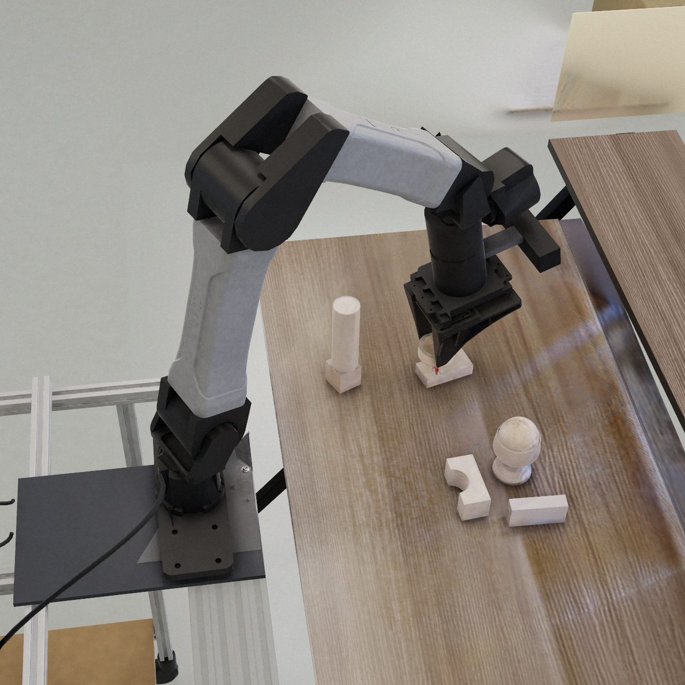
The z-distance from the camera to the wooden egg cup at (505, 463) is 1.27 metres.
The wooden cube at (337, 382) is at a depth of 1.37 metres.
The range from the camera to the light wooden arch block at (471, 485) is 1.26 metres.
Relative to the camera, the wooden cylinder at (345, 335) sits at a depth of 1.32 metres.
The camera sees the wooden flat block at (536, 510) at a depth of 1.25 metres.
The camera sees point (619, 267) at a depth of 1.34 metres.
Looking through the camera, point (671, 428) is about 1.35 metres away.
